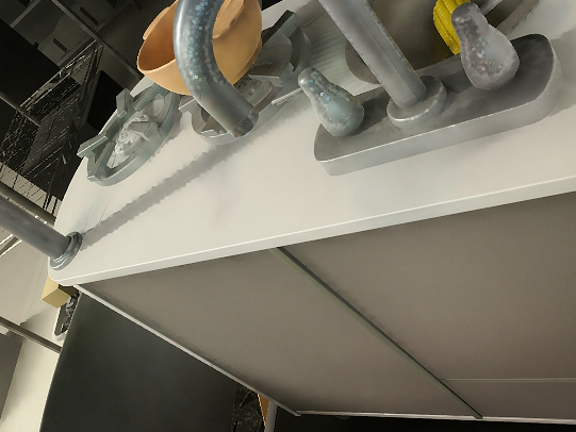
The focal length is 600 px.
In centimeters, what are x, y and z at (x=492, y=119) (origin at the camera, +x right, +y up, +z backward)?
(11.1, 5.2, -32.6)

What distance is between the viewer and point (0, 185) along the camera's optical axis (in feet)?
4.69

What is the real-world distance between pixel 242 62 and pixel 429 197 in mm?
229

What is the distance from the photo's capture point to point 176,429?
0.69 metres

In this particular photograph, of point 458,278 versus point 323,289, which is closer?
point 458,278

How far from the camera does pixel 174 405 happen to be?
0.71 m

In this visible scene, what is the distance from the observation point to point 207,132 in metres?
0.50

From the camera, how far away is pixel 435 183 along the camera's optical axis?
1.120ft

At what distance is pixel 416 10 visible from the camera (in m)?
0.50

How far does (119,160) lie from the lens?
64.0 centimetres

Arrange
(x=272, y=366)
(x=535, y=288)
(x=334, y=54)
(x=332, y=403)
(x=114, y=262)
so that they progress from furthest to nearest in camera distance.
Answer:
(x=332, y=403) > (x=272, y=366) > (x=114, y=262) > (x=334, y=54) > (x=535, y=288)

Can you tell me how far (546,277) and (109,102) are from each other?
1.91m

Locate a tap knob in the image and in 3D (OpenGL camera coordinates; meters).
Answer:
[490,60], at (0.106, 0.081, -0.314)

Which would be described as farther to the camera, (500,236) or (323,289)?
(323,289)

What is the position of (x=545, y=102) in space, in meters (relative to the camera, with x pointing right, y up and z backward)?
(0.135, 0.059, -0.314)

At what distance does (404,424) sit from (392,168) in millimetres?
505

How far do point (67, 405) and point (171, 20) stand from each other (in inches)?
16.74

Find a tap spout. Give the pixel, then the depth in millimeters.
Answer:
(392, 70), 337 millimeters

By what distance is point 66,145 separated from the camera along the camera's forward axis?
1.97 meters
